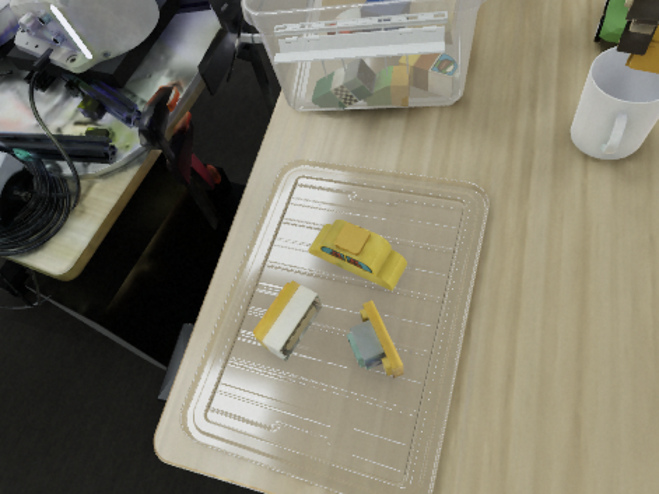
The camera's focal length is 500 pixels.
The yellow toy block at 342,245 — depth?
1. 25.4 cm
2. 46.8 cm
2
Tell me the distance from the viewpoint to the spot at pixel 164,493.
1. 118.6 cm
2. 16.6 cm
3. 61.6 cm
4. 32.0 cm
1
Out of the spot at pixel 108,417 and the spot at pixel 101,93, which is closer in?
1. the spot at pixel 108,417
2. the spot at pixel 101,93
2
